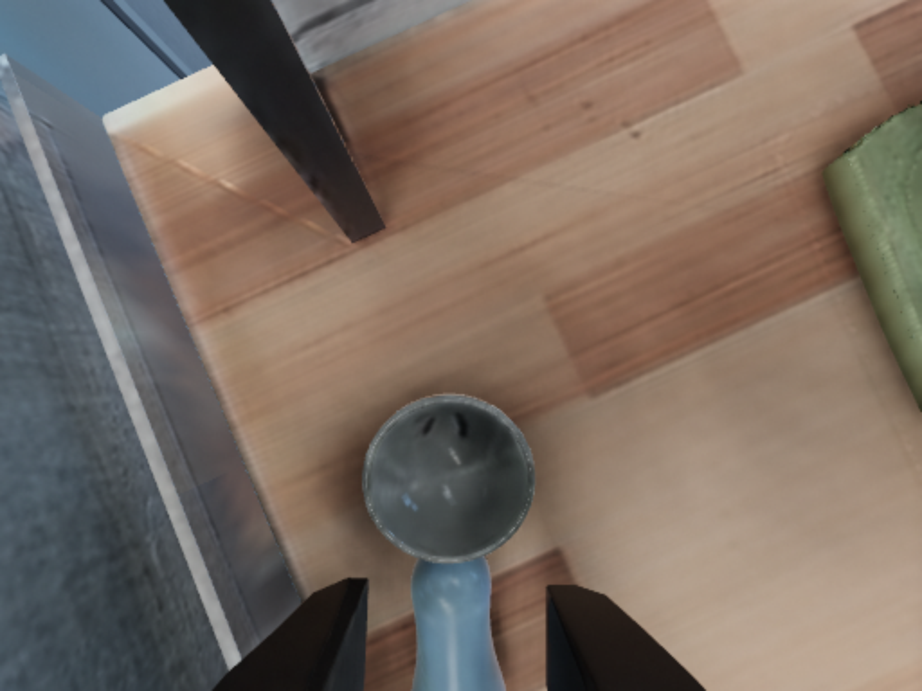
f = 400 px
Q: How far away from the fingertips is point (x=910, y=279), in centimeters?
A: 13.2
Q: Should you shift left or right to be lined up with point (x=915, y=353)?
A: right
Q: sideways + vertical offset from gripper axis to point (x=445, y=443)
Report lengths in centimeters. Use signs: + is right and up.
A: [-0.3, +3.7]
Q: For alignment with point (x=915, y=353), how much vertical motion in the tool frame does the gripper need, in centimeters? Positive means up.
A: +6.0
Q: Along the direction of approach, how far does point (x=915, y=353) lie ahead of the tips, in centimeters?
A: 1.0
